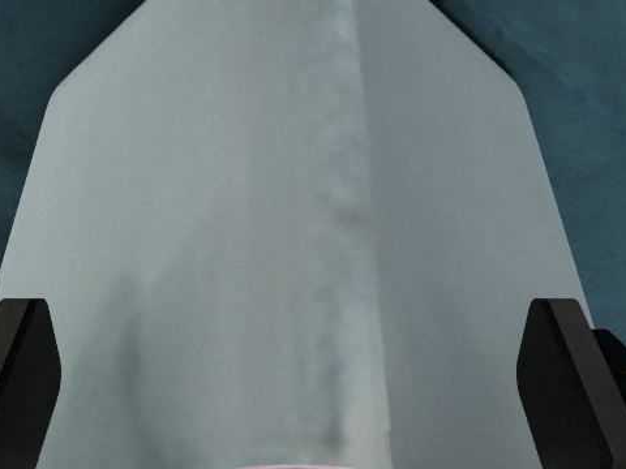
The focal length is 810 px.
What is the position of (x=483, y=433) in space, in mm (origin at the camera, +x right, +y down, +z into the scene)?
(31, 36, 149)

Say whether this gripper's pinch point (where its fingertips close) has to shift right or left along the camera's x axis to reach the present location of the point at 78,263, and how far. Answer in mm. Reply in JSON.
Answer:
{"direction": "left", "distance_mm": 50}

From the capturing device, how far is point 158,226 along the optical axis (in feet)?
0.544

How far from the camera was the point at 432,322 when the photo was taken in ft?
0.505

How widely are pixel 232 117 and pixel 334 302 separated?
50 mm

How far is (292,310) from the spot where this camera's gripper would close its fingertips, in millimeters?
16

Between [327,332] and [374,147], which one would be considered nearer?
[327,332]

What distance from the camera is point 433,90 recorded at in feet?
0.685

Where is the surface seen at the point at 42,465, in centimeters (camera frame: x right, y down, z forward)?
(-5.3, 4.5, 15.6)

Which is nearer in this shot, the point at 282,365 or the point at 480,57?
the point at 282,365

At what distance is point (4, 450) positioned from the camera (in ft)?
0.393

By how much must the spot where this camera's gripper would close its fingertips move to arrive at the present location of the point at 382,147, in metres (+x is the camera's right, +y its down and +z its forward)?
(0.019, -0.033, 0.020)

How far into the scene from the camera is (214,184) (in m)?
0.158

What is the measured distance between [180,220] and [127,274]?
1.8cm

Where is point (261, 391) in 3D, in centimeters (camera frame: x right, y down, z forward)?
(-0.8, 2.5, 12.6)

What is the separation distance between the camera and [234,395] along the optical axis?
12.7cm

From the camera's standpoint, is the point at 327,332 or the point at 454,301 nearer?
the point at 327,332

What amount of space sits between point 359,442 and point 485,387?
0.142 feet

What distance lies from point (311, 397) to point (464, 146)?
102 millimetres

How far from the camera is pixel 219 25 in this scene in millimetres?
190

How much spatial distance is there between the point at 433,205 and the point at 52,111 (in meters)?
0.136

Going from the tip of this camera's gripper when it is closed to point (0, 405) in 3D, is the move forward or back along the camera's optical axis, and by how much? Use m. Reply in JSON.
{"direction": "back", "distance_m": 0.034}

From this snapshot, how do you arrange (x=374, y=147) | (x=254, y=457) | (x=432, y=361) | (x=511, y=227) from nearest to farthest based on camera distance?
1. (x=254, y=457)
2. (x=432, y=361)
3. (x=374, y=147)
4. (x=511, y=227)

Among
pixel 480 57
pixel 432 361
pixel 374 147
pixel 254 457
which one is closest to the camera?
pixel 254 457

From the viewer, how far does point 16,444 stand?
4.92 inches

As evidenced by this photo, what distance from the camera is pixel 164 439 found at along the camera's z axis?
131mm
